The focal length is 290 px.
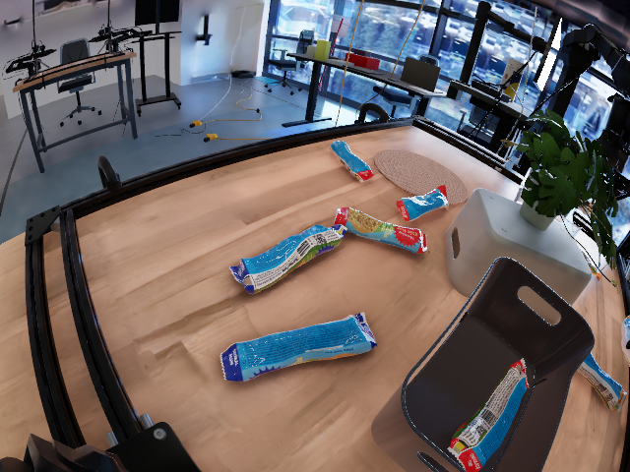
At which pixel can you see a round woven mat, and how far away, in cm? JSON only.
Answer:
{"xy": [412, 165], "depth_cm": 53.8}

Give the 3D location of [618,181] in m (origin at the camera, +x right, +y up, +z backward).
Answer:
(0.499, 0.090, -0.273)

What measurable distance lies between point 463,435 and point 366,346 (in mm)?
109

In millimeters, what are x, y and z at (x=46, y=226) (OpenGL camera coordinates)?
(-331, 12, -244)

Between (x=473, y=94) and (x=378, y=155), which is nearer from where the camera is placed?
(x=378, y=155)

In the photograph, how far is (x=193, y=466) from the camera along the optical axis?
0.123 m

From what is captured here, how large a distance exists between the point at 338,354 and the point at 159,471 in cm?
16.0

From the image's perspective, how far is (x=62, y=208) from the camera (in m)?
0.279

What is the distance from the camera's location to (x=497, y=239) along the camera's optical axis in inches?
9.99

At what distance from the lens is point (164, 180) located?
0.374 meters

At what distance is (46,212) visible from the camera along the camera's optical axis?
26.0 cm

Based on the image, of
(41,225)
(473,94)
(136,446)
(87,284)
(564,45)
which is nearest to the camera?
(136,446)

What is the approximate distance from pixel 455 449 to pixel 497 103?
1.053 meters

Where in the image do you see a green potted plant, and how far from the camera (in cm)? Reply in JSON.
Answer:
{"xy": [554, 196], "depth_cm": 18.8}

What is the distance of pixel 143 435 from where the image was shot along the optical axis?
0.423 feet

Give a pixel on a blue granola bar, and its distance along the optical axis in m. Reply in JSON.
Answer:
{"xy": [272, 270], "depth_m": 0.267}

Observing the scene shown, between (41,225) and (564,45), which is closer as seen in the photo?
(41,225)

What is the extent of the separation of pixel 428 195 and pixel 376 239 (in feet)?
0.489

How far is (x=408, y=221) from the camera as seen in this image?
0.383m

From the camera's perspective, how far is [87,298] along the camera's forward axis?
7.82 inches
